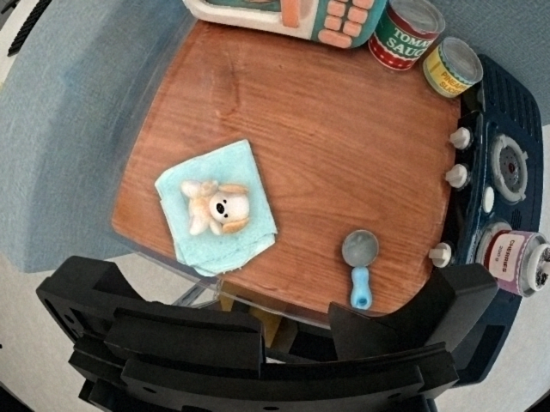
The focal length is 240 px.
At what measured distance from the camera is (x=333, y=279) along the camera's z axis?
236mm

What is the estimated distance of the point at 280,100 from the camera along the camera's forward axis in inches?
9.50

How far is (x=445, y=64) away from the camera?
0.190m

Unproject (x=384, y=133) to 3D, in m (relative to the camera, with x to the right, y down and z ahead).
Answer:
(0.121, -0.080, 0.238)

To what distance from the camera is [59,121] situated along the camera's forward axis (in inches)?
8.02

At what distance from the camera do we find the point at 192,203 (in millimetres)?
213

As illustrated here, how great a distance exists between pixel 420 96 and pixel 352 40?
10.8 cm

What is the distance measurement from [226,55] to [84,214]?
31.3 cm

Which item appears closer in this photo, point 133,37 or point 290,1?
point 290,1

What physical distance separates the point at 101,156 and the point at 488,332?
0.634 metres

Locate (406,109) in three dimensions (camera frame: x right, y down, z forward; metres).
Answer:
(0.155, -0.114, 0.237)

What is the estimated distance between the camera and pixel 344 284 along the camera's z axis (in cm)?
23.6

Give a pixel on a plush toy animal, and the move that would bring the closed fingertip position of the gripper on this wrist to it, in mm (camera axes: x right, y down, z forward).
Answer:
(231, 198), offset (-38, -75, 56)

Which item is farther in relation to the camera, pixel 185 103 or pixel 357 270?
pixel 185 103

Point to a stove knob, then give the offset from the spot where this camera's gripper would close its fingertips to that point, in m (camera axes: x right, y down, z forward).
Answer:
(464, 135), offset (0.215, -0.149, 0.052)

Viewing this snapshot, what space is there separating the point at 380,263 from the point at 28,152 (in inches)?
17.34

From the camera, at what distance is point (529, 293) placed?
13.0cm

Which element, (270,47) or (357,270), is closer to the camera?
(357,270)

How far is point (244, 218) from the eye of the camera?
21.6 centimetres
